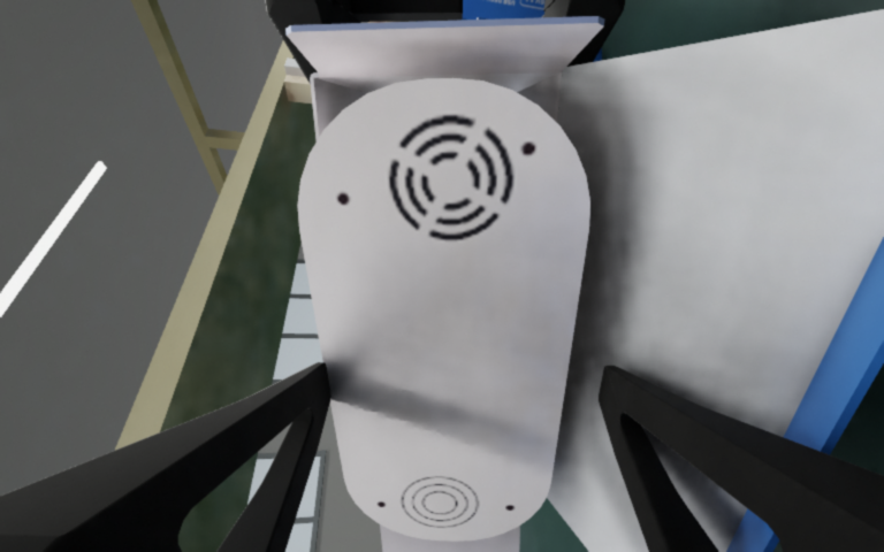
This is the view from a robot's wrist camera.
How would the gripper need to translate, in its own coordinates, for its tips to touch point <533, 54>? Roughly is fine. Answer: 2 cm right, 9 cm up, 2 cm forward.
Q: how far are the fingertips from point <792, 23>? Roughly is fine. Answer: 21 cm.
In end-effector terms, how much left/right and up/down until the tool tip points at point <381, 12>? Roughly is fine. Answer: 4 cm left, 12 cm up.
